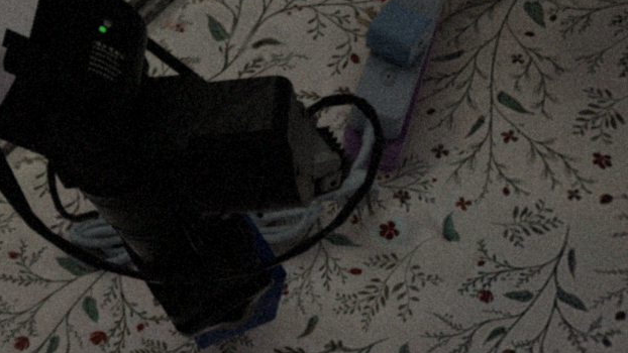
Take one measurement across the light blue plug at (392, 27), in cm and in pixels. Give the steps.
Actual size ~ 4.2 cm
Edges: (379, 54), (404, 5)
Size in the image = sqrt((404 - 379)**2 + (54 - 5)**2) = 55 px
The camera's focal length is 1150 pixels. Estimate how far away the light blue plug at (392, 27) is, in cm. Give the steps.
Distance from the camera = focal length * actual size / size in the image = 1150 * 4.2 / 55 = 87.8 cm
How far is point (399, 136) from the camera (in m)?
0.920
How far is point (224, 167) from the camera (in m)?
0.582
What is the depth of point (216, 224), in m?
0.694
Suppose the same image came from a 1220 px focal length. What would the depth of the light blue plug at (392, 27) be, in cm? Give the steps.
Distance from the camera = focal length * actual size / size in the image = 1220 * 4.2 / 55 = 93.2 cm
